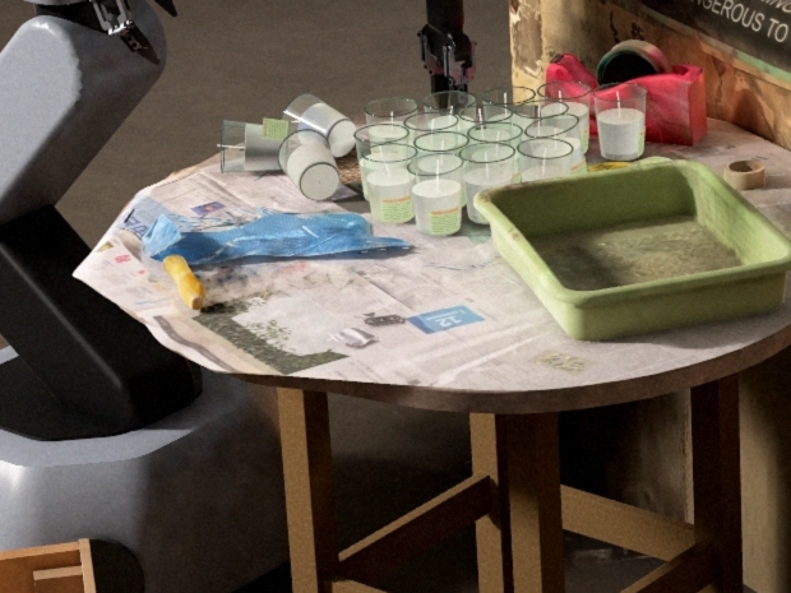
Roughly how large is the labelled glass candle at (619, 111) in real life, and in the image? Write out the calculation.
Actual size ≈ 10.3 cm
Opposite edges: (619, 83), (619, 160)
Apparent size = 160 − 83 = 77 px
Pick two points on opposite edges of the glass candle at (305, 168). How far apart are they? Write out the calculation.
Actual size ≈ 6.5 cm
Opposite edges: (291, 180), (330, 148)
Apparent size = √((330 − 291)² + (180 − 148)²) = 50 px
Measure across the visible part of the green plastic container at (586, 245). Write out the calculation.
Actual size ≈ 31.0 cm
Opposite edges: (514, 268), (776, 227)
Apparent size = √((776 − 514)² + (268 − 227)²) = 265 px
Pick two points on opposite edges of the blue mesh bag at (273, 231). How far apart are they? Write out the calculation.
Actual size ≈ 27.9 cm
Opposite edges: (141, 242), (368, 224)
Apparent size = √((368 − 141)² + (242 − 224)²) = 228 px
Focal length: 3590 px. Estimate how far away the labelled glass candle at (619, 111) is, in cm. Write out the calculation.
Distance from the camera = focal length × actual size / apparent size = 3590 × 10.3 / 77 = 480.2 cm
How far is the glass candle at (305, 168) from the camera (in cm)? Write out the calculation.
Distance from the camera = focal length × actual size / apparent size = 3590 × 6.5 / 50 = 466.7 cm
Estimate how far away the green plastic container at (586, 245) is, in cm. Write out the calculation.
Distance from the camera = focal length × actual size / apparent size = 3590 × 31.0 / 265 = 420.0 cm
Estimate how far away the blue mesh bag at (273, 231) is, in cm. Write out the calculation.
Distance from the camera = focal length × actual size / apparent size = 3590 × 27.9 / 228 = 439.3 cm
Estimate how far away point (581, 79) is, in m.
4.653
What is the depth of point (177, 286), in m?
4.229
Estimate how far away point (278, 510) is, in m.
4.945
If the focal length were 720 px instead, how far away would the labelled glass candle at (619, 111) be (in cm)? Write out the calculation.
Distance from the camera = focal length × actual size / apparent size = 720 × 10.3 / 77 = 96.3 cm
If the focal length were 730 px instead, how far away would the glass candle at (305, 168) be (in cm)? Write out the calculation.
Distance from the camera = focal length × actual size / apparent size = 730 × 6.5 / 50 = 94.9 cm
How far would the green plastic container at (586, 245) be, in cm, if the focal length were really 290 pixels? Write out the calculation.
Distance from the camera = focal length × actual size / apparent size = 290 × 31.0 / 265 = 33.9 cm
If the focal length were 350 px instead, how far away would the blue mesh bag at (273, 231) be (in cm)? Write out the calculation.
Distance from the camera = focal length × actual size / apparent size = 350 × 27.9 / 228 = 42.8 cm
